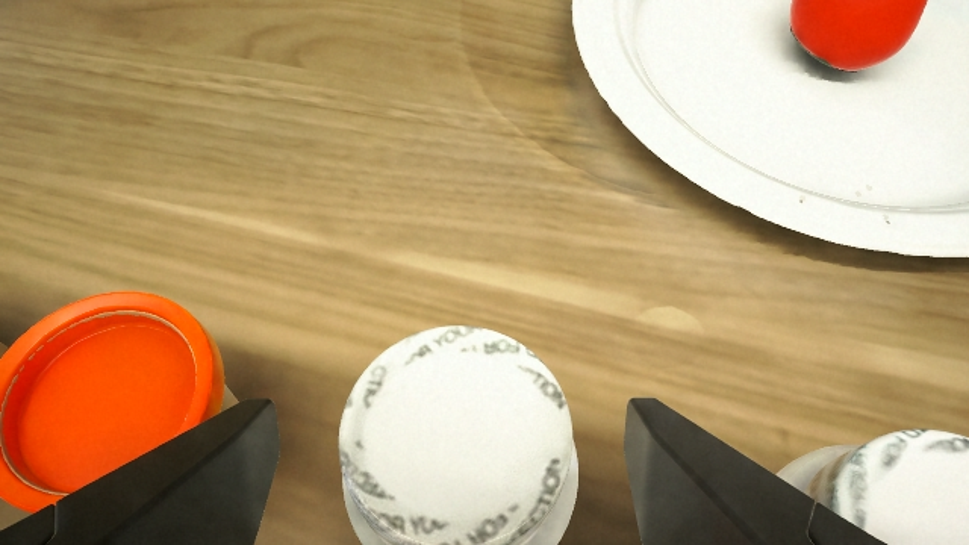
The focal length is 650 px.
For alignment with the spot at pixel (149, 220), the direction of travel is left.
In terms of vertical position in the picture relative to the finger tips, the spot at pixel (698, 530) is further down.
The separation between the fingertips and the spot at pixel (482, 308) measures 11.0 cm.
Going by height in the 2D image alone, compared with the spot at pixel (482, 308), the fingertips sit lower.
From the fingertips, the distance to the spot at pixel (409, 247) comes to 12.7 cm.
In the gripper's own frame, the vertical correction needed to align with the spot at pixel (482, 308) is 2.4 cm down.
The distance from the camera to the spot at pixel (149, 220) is 23.2 cm.
